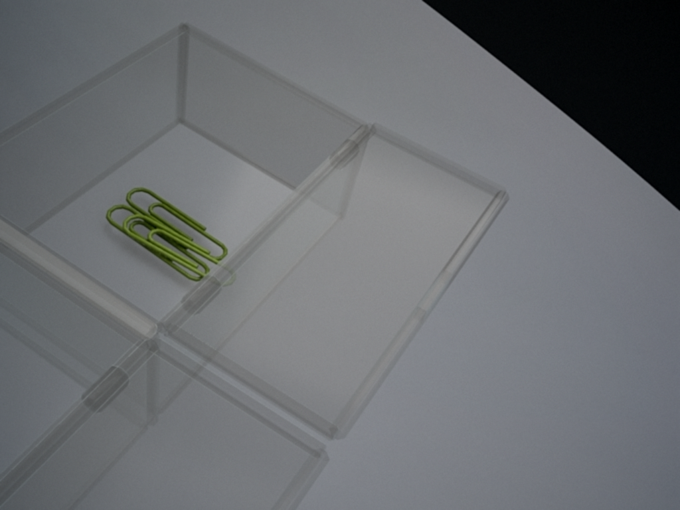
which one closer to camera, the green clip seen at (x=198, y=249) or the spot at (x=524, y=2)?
The green clip seen at (x=198, y=249)

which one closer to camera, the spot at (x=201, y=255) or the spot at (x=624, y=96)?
The spot at (x=201, y=255)

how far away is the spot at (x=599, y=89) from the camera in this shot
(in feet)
5.5 feet

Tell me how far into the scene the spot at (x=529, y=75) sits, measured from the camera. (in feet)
5.5 feet

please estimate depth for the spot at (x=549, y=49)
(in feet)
5.7 feet

